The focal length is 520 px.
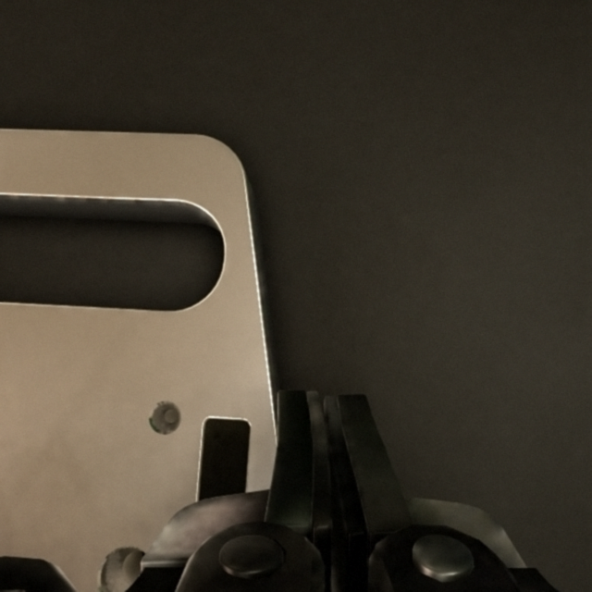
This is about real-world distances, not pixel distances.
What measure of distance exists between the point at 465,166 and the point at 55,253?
0.125 metres

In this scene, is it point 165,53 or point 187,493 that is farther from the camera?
point 165,53

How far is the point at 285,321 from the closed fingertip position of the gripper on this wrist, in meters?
0.065

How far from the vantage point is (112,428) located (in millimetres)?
128

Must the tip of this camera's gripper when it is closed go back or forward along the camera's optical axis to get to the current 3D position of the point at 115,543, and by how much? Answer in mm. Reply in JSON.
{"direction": "forward", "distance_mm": 34}

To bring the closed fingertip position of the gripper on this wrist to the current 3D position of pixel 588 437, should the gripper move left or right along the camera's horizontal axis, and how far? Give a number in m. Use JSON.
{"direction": "right", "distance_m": 0.074}

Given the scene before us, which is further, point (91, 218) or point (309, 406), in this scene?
point (91, 218)

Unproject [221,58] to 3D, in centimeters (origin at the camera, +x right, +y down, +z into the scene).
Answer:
(-2.3, -7.5, 16.5)

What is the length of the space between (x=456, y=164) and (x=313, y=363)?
72mm

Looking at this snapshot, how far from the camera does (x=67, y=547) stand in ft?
0.410

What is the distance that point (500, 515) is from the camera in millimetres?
139

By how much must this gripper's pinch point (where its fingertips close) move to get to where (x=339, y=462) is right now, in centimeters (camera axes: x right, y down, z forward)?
(0.1, -0.6, -2.4)

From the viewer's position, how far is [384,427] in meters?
0.145

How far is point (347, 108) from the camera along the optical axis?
15.9 centimetres

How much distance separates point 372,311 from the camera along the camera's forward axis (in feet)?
0.491

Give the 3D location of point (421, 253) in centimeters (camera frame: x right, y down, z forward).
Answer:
(3.6, -1.2, 15.1)

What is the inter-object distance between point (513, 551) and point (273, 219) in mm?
116

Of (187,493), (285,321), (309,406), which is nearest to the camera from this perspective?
(309,406)

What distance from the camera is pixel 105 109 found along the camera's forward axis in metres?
0.165

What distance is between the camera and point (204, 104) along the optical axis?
0.163 meters

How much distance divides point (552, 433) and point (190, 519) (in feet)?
0.383

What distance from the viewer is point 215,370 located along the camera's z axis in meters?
0.129

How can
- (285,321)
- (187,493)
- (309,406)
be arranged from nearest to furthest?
(309,406), (187,493), (285,321)

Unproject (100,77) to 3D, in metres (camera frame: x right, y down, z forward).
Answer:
(-0.062, -0.070, 0.167)

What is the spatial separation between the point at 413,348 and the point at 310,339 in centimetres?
2.9

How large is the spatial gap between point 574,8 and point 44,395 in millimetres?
188
